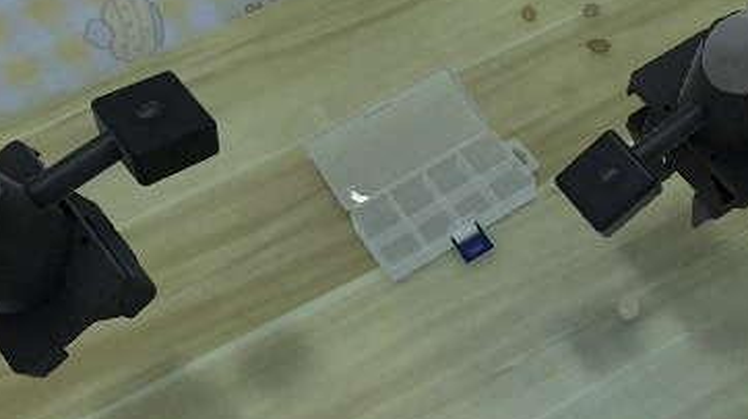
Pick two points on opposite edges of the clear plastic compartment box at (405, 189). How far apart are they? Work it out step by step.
Real span ≈ 13.9 cm
Edge pixels: (353, 221), (497, 134)
Apparent span = √((497 - 353)² + (221 - 134)²) = 168 px
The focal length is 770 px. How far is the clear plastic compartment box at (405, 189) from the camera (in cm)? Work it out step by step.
Depth = focal length × real span / apparent span = 770 × 13.9 / 168 = 63.7 cm
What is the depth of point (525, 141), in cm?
64.8
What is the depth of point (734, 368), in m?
0.56
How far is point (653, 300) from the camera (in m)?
0.59
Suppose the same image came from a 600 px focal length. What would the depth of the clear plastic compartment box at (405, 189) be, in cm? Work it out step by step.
Depth = focal length × real span / apparent span = 600 × 13.9 / 168 = 49.6 cm
